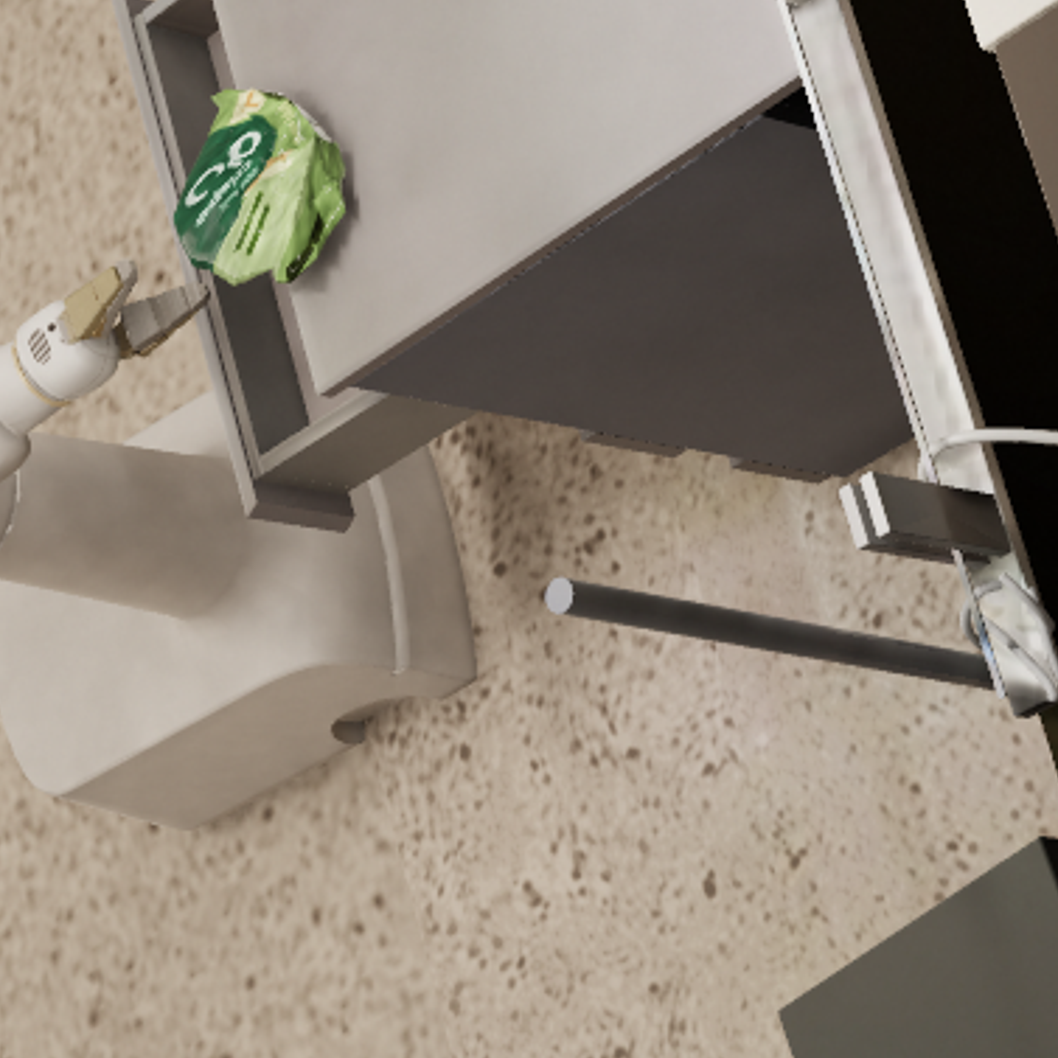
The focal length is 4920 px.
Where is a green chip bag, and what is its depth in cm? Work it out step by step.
Pixel: (284, 211)
Edge pixels: (234, 286), (296, 104)
Apparent size = √((296 - 234)² + (286 - 104)²) = 192 px
Real size ≈ 17.7 cm
Depth = focal length × real size / apparent size = 4920 × 17.7 / 192 = 453.6 cm
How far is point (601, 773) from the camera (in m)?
5.225
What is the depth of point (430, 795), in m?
5.404
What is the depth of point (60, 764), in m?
5.487
